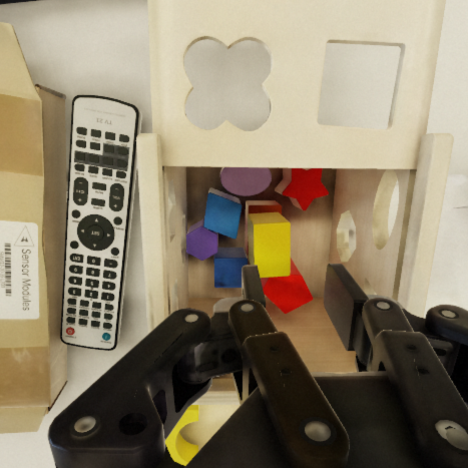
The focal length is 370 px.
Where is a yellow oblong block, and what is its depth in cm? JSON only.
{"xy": [270, 244], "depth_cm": 23.6}
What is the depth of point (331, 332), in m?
0.26
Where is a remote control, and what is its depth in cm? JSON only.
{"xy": [111, 194], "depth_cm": 28.3}
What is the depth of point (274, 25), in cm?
15.8
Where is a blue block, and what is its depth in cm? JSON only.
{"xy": [224, 215], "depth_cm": 26.2}
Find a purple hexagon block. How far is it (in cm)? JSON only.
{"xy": [207, 248], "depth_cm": 27.4}
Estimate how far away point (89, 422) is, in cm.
7.8
